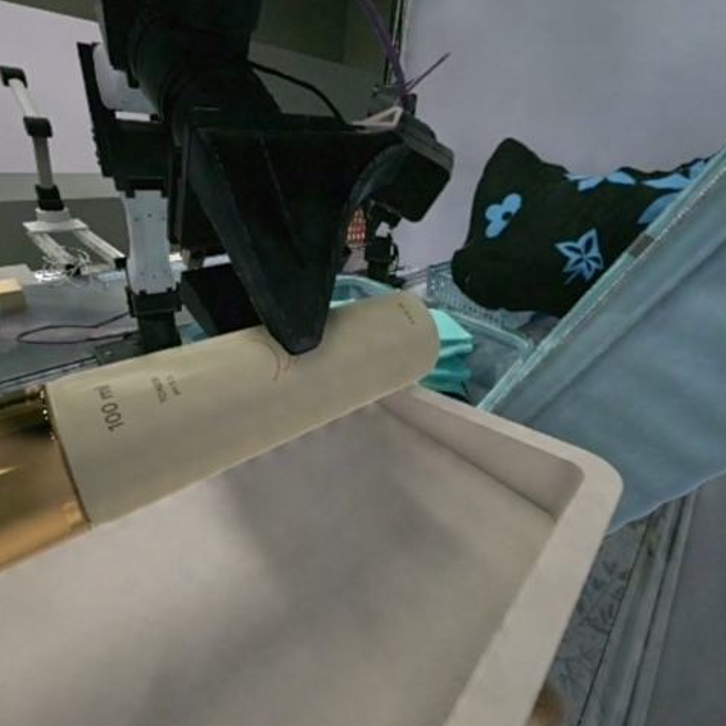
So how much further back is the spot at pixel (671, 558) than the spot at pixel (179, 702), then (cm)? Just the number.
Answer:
37.7
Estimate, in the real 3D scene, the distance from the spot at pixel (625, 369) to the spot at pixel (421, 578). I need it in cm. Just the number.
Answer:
16.3
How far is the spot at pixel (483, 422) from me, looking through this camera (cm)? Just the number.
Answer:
22.0
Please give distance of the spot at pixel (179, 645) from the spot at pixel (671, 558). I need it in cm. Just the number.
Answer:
59.0
